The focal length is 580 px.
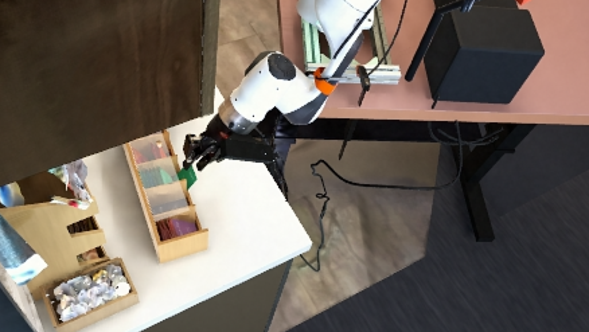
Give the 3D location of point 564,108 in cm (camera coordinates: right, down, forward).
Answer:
(77.9, -16.7, 167.7)

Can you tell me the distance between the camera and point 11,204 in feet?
3.100

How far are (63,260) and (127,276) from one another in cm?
13.7

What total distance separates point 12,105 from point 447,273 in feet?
6.725

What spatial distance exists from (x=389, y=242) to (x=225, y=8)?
1478 mm

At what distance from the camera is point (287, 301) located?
2.205 m

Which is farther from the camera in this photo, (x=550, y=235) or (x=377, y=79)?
(x=550, y=235)

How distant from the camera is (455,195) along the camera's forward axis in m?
2.582

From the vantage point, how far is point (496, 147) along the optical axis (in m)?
2.258

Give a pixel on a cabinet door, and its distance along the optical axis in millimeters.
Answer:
[210,53], 696 millimeters

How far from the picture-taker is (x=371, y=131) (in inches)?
85.79

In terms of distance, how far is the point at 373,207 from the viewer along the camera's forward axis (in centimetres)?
248.5

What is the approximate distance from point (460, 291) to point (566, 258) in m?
0.534

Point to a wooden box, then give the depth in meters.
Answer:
(110, 308), 1.197 meters

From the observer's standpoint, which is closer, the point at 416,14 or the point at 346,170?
the point at 416,14

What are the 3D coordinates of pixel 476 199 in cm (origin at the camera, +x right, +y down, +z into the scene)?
(77.8, 14.3, 248.2)

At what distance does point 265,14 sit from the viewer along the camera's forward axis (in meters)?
3.023

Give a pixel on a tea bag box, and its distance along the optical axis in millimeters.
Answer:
[147,159], 1216 millimeters

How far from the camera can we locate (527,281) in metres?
2.403
